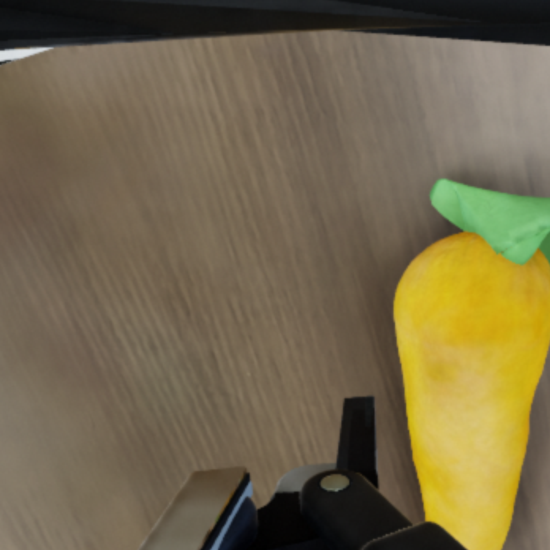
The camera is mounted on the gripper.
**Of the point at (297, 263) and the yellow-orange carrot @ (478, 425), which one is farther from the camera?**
the point at (297, 263)

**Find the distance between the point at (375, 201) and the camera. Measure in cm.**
20.0 centimetres

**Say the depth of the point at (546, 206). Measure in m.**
0.167 metres

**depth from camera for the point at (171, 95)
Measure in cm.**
19.9 centimetres

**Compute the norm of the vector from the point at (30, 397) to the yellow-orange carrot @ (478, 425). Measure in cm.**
13.4 centimetres

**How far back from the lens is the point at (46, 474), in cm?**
23.2 centimetres

